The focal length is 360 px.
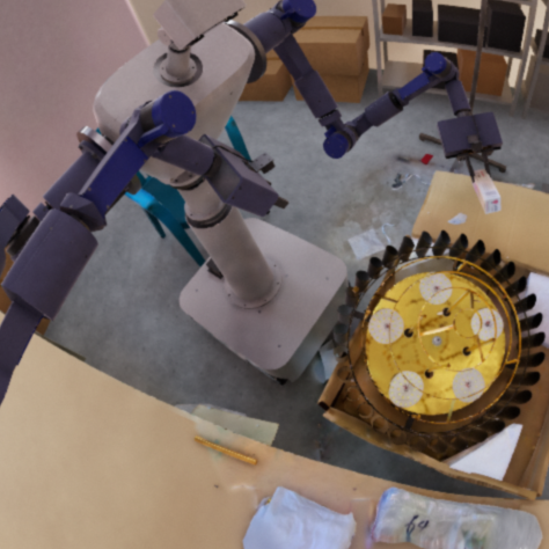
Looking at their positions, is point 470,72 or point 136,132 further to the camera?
point 470,72

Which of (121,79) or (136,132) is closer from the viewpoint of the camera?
(136,132)

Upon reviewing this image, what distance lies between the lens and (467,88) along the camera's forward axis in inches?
81.43

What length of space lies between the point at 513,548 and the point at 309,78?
117.9 cm

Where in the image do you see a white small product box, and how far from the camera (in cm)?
[484, 195], 68.7 cm

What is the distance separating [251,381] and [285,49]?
53.33 inches

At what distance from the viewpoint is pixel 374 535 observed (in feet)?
1.760

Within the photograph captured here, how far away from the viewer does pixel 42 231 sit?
293 millimetres

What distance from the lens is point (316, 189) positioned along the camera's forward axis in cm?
208.1

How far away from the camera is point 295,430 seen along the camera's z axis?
4.828ft

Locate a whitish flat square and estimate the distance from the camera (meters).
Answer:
(365, 242), 1.832 meters

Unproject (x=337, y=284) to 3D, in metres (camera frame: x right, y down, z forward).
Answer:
(0.249, 0.040, 1.418)

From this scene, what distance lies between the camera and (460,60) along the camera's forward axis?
6.517ft

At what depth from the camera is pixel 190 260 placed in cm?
204.1

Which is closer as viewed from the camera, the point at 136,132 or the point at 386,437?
the point at 136,132

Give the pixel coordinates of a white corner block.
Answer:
(496, 466)

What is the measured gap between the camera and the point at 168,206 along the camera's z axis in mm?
1661

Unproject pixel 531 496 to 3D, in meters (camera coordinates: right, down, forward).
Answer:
(0.514, 0.460, 0.508)

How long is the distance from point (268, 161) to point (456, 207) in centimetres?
62.2

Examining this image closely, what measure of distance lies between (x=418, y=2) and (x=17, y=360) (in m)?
2.707
